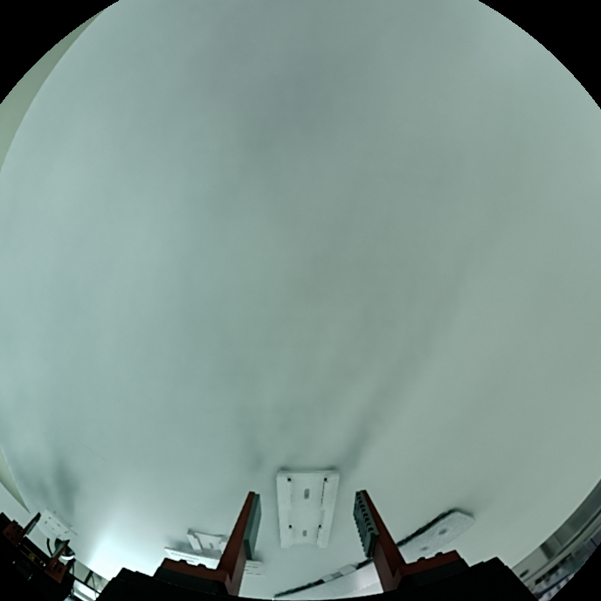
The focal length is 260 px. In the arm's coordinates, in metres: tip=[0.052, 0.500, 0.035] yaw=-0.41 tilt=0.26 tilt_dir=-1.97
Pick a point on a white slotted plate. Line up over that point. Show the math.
White slotted plate: at (299, 511)
Going straight down, the gripper lands at: (306, 480)
Offset right in the image ≈ -0.005 m
Offset up in the image ≈ -0.039 m
Image right, in the arm's axes = (cos(yaw), sin(yaw)) = (cos(-0.41), sin(-0.41)) = (0.917, -0.399)
Image up, in the arm's axes = (-sin(yaw), cos(yaw)) = (0.399, 0.917)
Move = offset right × image right + offset up × image up = -0.005 × (0.917, -0.399) + (-0.039) × (0.399, 0.917) = (-0.020, -0.034) m
Goal = tip + move = (0.052, 0.500) + (-0.020, -0.034) = (0.032, 0.466) m
Distance to move = √((-0.020)² + (-0.034)²) = 0.039 m
Lined up already (within 0.02 m)? 0.039 ≥ 0.02, so no
